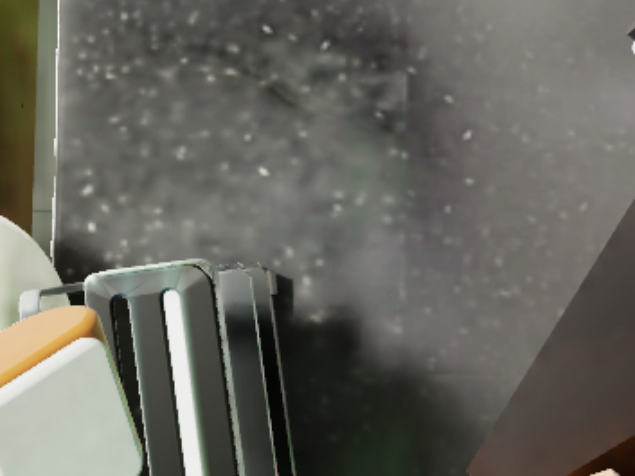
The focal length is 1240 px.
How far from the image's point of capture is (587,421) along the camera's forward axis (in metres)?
0.044

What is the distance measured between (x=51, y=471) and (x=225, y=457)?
0.174 metres

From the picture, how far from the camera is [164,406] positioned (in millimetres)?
339

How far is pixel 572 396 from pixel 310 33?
1.718 feet

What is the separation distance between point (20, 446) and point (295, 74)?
413 millimetres

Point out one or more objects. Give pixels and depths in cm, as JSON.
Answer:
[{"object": "dark grey rack", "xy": [247, 449], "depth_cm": 40.4}]

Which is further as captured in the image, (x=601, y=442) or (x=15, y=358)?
(x=15, y=358)

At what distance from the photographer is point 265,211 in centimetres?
56.1

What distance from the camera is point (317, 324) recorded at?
560 mm

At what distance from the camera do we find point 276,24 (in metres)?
0.563

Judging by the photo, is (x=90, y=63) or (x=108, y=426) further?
(x=90, y=63)

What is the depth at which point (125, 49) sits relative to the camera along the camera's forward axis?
56.3 cm

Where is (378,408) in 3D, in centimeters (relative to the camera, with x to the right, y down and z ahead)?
(2.7, 7.6, 56.0)

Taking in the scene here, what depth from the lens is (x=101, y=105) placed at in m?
0.563

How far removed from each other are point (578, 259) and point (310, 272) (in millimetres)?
120

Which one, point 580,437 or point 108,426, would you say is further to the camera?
point 108,426

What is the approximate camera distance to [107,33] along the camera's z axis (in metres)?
0.563

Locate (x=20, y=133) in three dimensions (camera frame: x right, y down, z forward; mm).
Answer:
(-283, -99, 1164)
